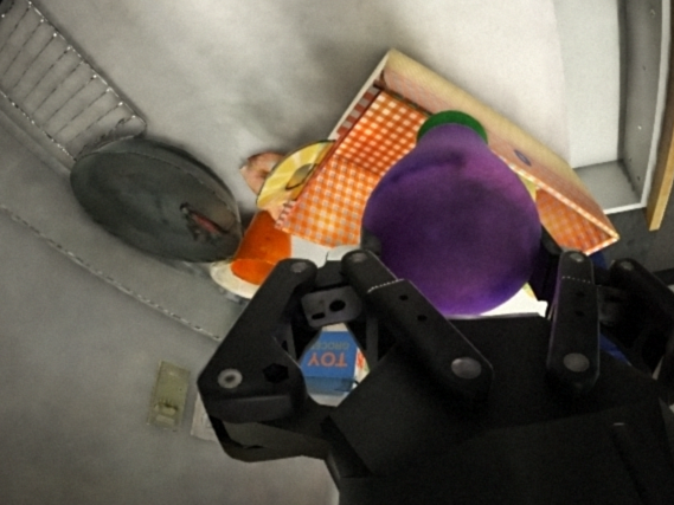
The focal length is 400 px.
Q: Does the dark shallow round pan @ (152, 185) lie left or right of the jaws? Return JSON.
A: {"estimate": "left"}
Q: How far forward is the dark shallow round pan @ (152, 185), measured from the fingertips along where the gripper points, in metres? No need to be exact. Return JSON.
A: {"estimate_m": 0.28}
